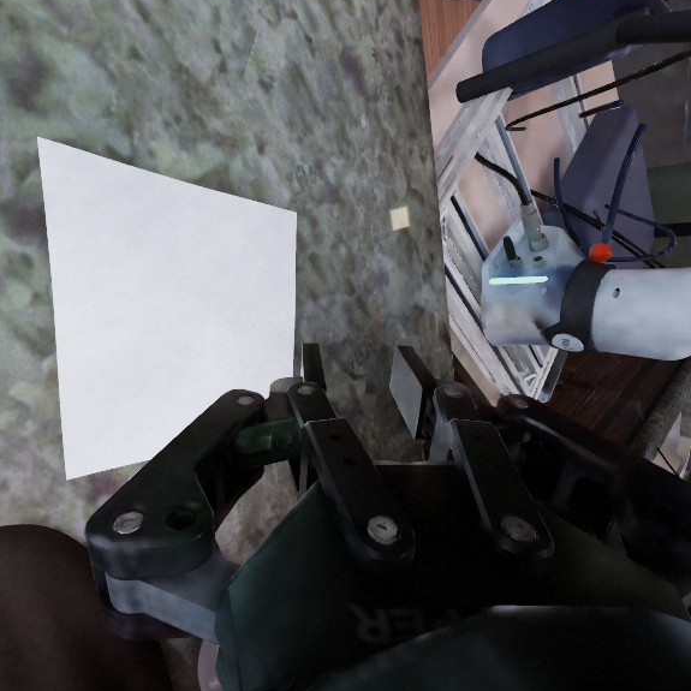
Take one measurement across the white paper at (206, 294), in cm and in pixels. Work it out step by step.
Actual size ≈ 14.9 cm
Endpoints: (54, 308), (295, 287)
Size in the image = √((295 − 54)² + (308 − 287)²) = 242 px
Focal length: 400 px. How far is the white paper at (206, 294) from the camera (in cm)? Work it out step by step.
Distance from the camera = focal length × actual size ÷ size in the image = 400 × 14.9 ÷ 242 = 24.6 cm
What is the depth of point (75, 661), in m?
0.20
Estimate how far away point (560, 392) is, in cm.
143.7
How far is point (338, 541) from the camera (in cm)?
7.7
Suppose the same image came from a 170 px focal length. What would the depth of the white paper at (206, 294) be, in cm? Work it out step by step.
Distance from the camera = focal length × actual size ÷ size in the image = 170 × 14.9 ÷ 242 = 10.5 cm
